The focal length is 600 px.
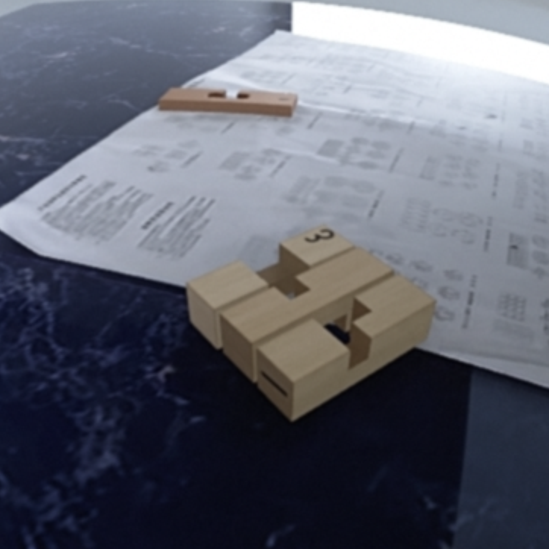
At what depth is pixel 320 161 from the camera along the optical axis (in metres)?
0.337

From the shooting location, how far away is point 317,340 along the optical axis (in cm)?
18.9

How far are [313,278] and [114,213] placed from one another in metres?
0.124

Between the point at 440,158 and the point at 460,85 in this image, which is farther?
the point at 460,85

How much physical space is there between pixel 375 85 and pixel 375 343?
0.319 metres

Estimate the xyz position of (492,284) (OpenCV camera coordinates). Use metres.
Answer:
(0.094, 0.002, 0.247)

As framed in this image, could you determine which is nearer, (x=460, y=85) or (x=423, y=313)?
(x=423, y=313)

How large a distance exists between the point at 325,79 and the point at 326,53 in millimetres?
82

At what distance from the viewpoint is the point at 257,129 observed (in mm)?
372

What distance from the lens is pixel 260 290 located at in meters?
0.209

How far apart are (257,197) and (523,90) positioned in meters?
0.321

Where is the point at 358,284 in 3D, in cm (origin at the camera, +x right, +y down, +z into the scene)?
(3.0, 0.3, 21.1)

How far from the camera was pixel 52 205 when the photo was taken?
0.950ft

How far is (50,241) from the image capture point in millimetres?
268

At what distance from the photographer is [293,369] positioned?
179 millimetres

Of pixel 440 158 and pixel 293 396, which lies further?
pixel 440 158

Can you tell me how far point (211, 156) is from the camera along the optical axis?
0.339 metres
